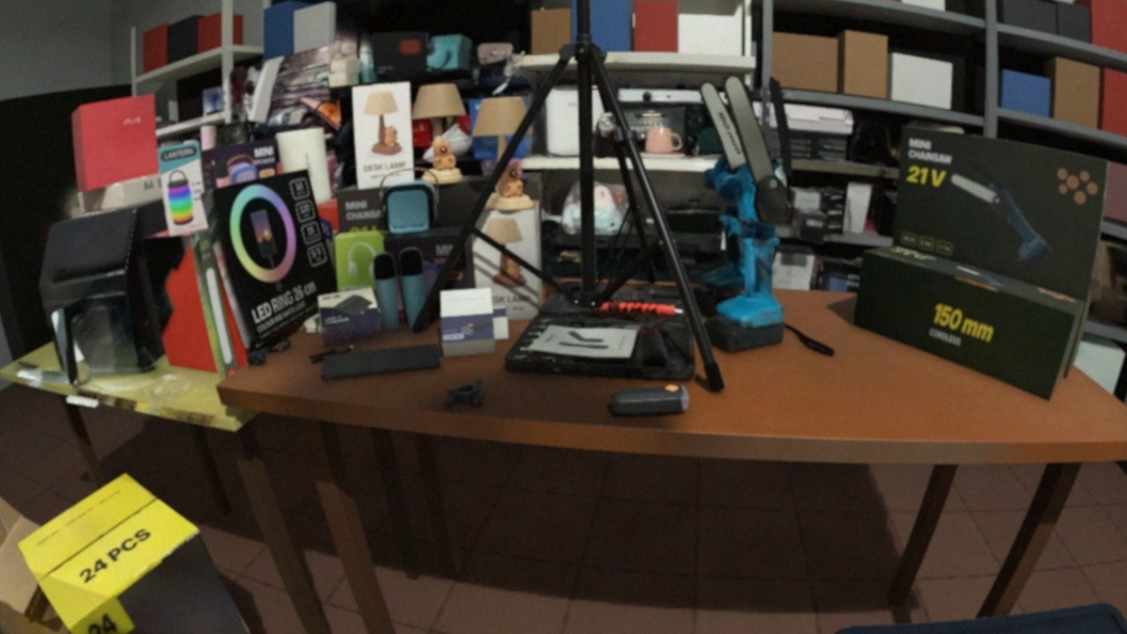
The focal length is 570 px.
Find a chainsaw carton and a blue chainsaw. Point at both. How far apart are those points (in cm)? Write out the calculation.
Chainsaw carton: pixel (994, 195), depth ~ 73.8 cm
Blue chainsaw: pixel (729, 331), depth ~ 78.6 cm
Gap across the image ~ 49.8 cm
Depth gap = 78.6 - 73.8 = 4.8 cm
Total distance = sqrt(gap across the image**2 + depth gap**2) = sqrt(49.8**2 + 4.8**2) = 50.0 cm
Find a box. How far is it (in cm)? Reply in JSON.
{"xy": [106, 570], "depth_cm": 64.0}
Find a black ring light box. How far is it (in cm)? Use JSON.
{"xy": [247, 230], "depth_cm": 75.8}
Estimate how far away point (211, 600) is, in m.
0.796
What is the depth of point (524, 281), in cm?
90.7
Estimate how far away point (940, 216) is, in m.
0.827
